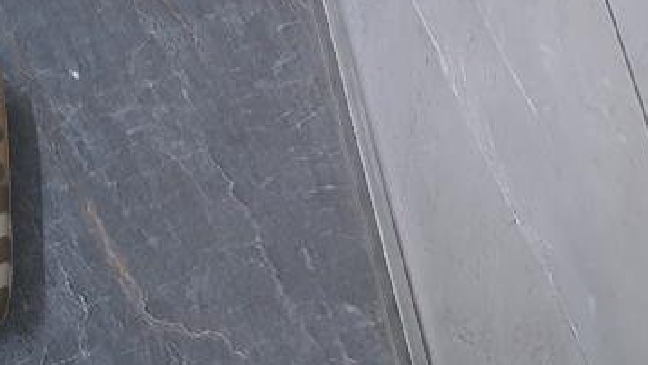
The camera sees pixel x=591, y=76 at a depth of 31 inches.
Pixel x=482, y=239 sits 34 inches from the camera.
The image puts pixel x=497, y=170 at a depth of 34 inches.
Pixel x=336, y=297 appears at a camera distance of 35 inches.
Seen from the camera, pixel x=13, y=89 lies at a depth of 34 inches.
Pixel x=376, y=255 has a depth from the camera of 37 inches.
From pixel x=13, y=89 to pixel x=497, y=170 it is 11 inches.
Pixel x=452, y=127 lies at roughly 35 inches from the camera.
